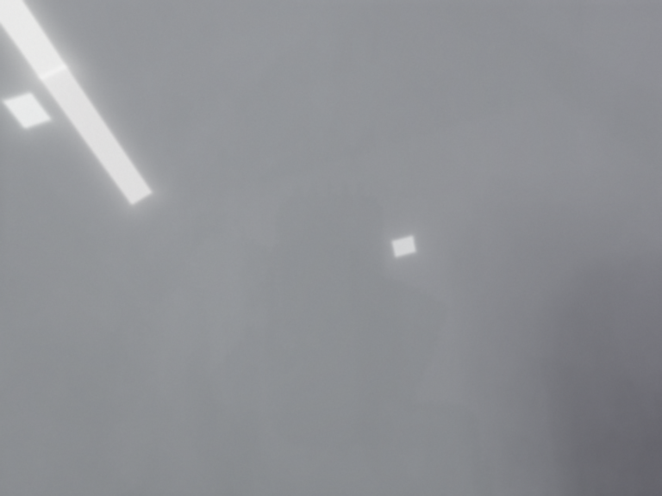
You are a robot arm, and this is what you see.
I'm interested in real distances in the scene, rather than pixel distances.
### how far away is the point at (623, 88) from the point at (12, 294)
Around 10.9cm.

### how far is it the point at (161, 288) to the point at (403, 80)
Around 5.4cm.

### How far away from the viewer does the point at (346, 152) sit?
Around 7.6cm.

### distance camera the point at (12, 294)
Around 7.5cm.

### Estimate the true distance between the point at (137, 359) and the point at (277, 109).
Around 4.8cm.

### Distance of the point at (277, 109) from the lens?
Around 7.6cm.

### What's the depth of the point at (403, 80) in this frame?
Around 7.6cm.

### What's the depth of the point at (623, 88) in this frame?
Around 7.7cm.

